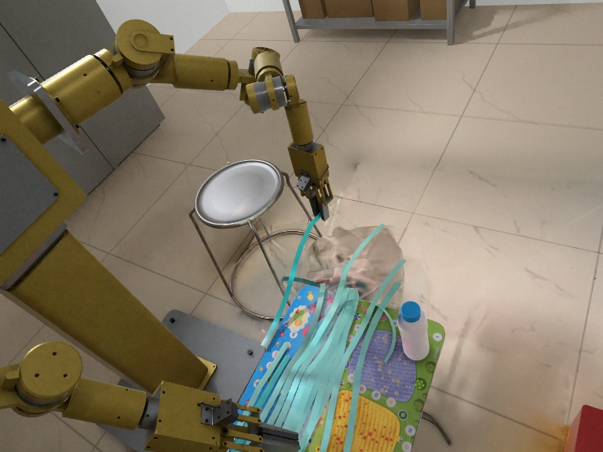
I need the actual distance from the white plastic bottle at (x=418, y=347) to the point at (x=78, y=35), not the on-screen one. (in mm)
2058 millimetres
Give the depth of the light blue strip at (x=266, y=373) relative to the camera. (in mm)
1077 millimetres
Estimate depth: the teal strip at (x=286, y=293). (in mm)
1167 millimetres
